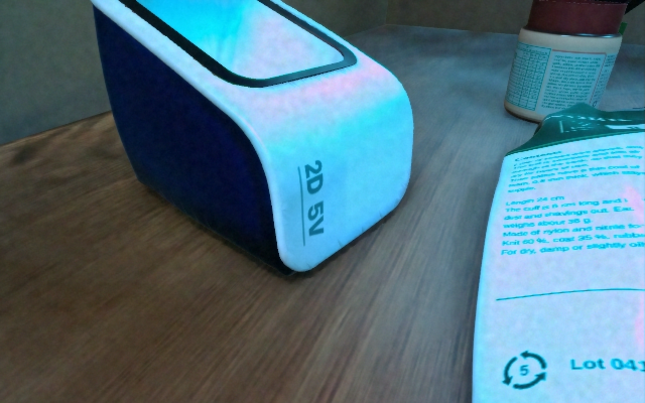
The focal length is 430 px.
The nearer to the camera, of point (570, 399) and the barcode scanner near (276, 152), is point (570, 399).
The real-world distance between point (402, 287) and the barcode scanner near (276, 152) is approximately 7 cm.
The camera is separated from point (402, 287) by 15 cm.
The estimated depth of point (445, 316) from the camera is 14 cm.
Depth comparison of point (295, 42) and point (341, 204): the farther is point (295, 42).
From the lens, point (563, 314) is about 11 cm away.
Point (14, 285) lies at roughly 15 cm from the camera.
